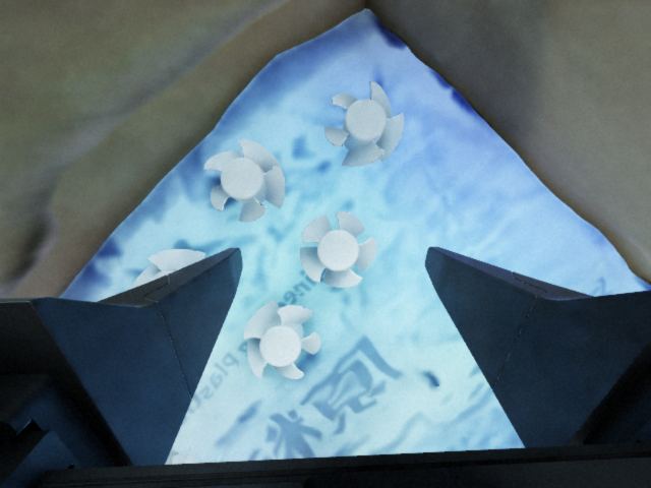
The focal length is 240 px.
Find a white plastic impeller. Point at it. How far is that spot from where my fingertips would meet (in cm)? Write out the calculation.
Where the fingertips would meet: at (335, 258), depth ≈ 11.2 cm
White plastic impeller: at (344, 254), depth ≈ 13.5 cm
Ahead = object depth − fingertip depth = 13.5 − 11.2 = 2.3 cm
Right of the fingertips ≈ 0.6 cm
Down from the fingertips ≈ -0.1 cm
Distance = √(ahead² + right² + down²) = √(2.3² + 0.6² + (-0.1)²) = 2.4 cm
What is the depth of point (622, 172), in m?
0.138
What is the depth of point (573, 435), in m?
0.056
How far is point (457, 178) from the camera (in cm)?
17.5
